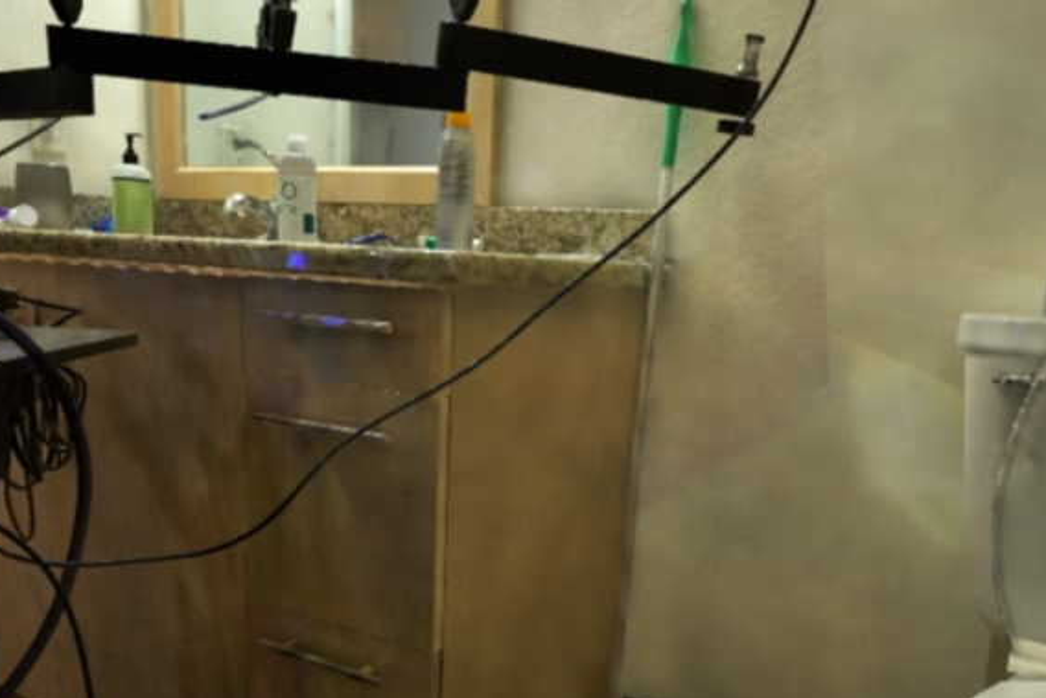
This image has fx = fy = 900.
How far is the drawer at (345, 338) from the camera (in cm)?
104.4
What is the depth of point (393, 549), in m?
1.048
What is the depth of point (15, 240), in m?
1.259
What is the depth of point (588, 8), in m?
1.407
